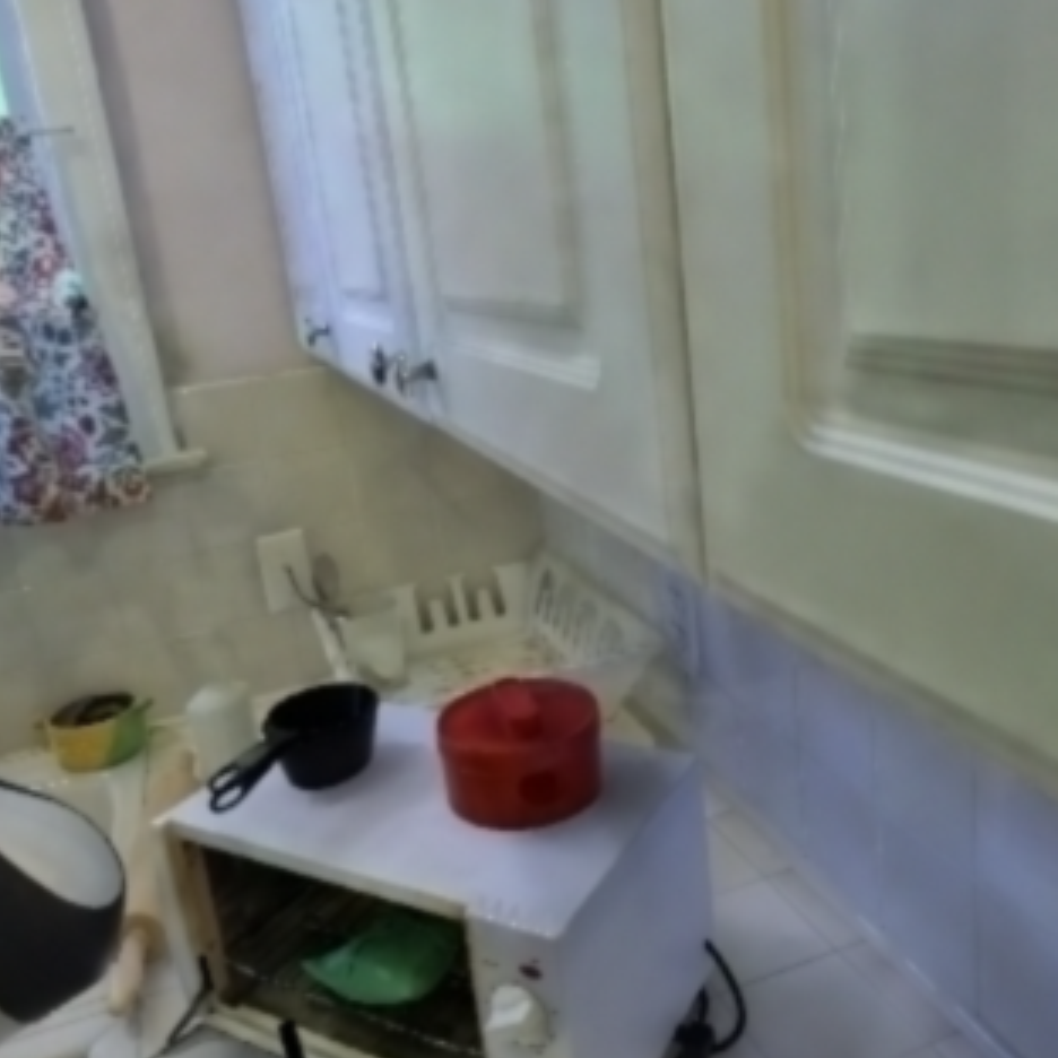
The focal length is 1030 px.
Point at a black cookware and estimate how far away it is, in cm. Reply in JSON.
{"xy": [313, 720], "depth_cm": 84.8}
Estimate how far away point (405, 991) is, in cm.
74.2
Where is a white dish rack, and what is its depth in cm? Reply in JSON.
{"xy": [506, 645], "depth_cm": 149.1}
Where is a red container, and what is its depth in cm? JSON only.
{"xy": [540, 764], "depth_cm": 69.1}
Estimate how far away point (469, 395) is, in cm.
55.7
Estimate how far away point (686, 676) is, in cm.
113.8
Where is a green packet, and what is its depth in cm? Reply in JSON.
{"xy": [381, 974], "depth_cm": 75.4}
